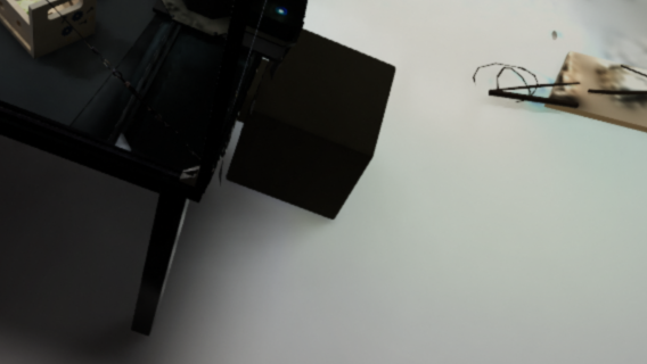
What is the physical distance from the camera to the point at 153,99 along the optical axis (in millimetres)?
1384

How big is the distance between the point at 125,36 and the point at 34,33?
0.186 meters

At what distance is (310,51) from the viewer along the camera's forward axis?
2.121 m

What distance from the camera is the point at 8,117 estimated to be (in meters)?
1.270

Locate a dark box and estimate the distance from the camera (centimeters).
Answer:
[333,121], 200.9 centimeters

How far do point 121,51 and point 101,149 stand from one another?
0.238 metres

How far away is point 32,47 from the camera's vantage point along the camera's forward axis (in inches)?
52.38

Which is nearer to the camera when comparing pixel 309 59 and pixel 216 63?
pixel 216 63

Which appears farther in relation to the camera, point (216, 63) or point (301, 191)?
point (301, 191)

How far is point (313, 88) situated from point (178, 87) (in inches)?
27.03

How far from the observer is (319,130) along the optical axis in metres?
1.979

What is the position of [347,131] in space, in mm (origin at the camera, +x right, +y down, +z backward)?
(66, -137, -2005)

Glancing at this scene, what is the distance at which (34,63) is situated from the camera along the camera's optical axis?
53.14 inches

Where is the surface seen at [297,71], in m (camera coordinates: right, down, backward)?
(-0.071, -0.308, -2.068)

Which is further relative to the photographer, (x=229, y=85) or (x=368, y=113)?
(x=368, y=113)

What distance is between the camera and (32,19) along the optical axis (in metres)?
1.271

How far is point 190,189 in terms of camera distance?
4.285 ft

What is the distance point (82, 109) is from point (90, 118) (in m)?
0.022
